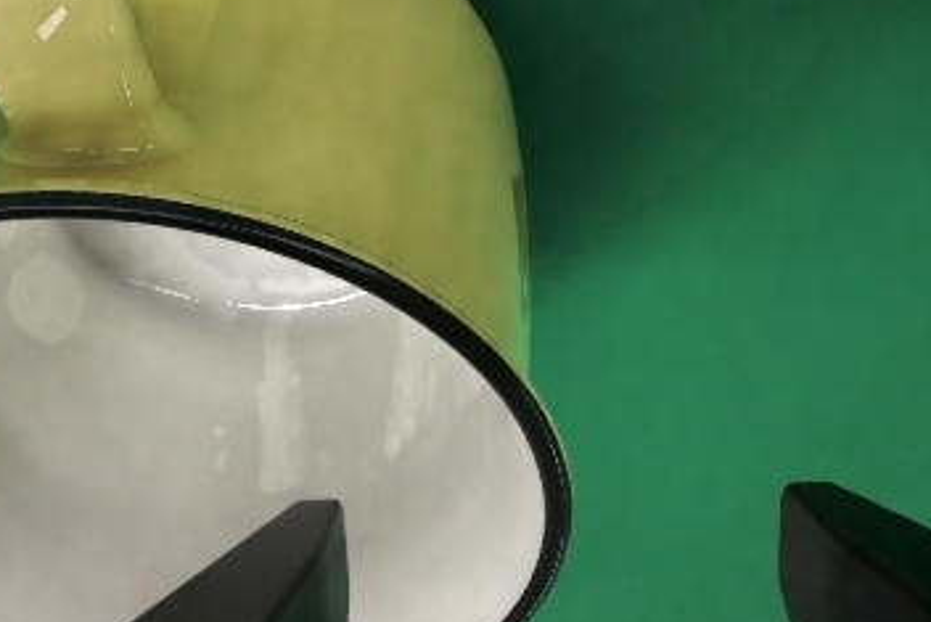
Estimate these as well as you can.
Prompt: In 3D, how far are the fingertips from the surface at 231,533 (centimeters)?
Response: ~8.9 centimeters.

